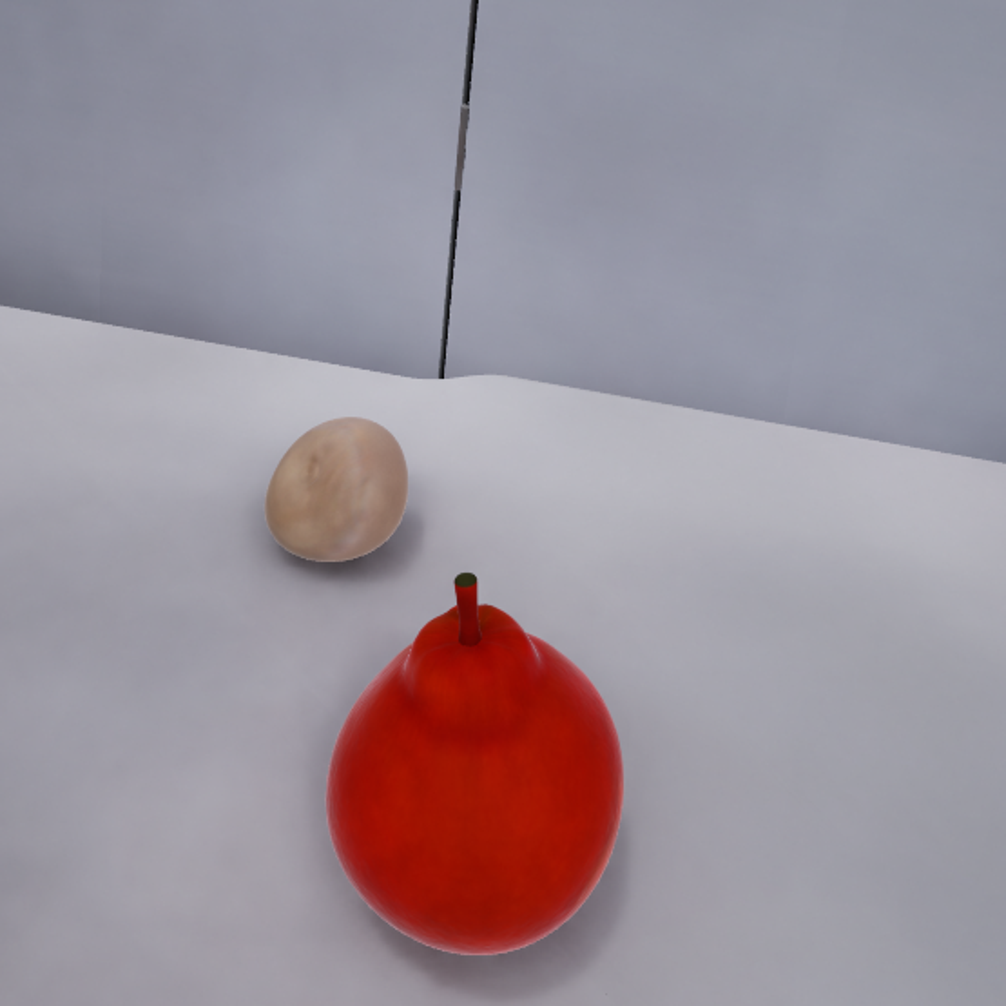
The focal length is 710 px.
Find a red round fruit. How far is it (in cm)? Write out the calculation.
Location: (432, 841)
Endpoints: (361, 692), (596, 884)
Span in the image = sqrt((596 - 361)^2 + (884 - 692)^2) = 303 px
True span ≈ 7.8 cm
Depth = focal length * true span / span in the image = 710 * 7.8 / 303 = 18.3 cm
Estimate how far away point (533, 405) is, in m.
0.450
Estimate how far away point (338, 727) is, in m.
0.249
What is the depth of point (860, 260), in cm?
41.4
